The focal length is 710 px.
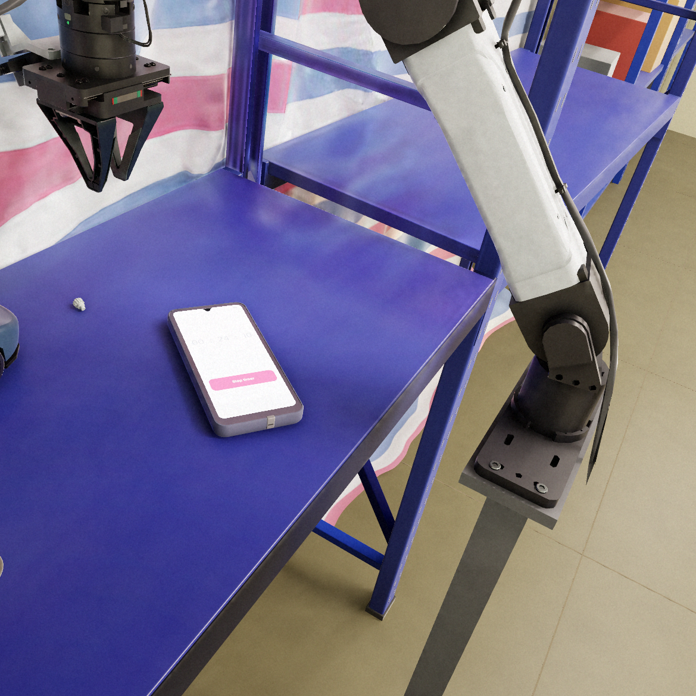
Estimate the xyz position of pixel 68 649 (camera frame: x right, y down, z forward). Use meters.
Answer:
(-0.165, 0.178, 0.417)

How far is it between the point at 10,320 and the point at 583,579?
1255 mm

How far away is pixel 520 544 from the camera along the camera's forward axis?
149.4 cm

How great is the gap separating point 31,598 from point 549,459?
1.283ft

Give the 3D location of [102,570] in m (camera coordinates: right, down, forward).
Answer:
(-0.160, 0.146, 0.462)

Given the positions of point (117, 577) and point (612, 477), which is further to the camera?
point (612, 477)

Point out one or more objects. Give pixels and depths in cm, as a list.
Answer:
- smartphone [231, 375]: 61.6 cm

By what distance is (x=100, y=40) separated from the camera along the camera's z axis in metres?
0.541

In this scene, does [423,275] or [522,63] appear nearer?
[423,275]

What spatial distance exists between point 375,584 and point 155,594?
0.864m

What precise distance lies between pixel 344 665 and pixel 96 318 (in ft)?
2.709

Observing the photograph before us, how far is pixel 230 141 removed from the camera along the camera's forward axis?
3.177 feet

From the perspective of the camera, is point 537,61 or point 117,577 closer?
point 117,577

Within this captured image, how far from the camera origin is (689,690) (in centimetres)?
128.6

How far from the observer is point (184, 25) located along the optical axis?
819 mm

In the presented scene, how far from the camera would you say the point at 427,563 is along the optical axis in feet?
4.644

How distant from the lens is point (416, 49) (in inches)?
18.27

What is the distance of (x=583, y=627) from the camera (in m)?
1.355
